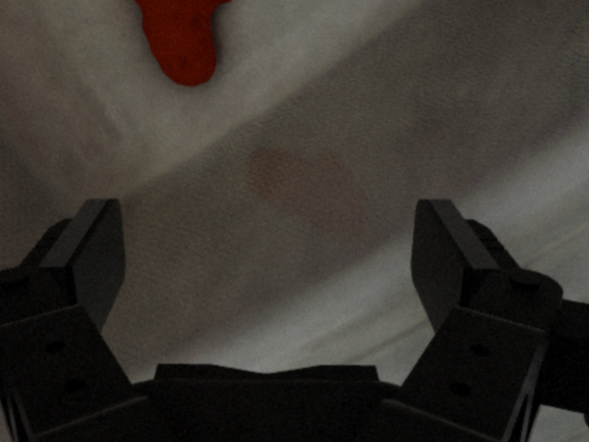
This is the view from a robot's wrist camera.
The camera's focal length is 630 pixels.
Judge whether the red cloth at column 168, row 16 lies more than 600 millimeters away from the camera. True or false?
false

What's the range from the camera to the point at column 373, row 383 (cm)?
around 9 centimeters

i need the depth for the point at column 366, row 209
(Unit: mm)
around 253 millimeters

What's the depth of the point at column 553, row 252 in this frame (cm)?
around 22 centimeters

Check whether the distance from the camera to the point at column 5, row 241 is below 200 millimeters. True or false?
false

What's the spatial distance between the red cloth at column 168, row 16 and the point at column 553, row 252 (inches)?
around 10 inches

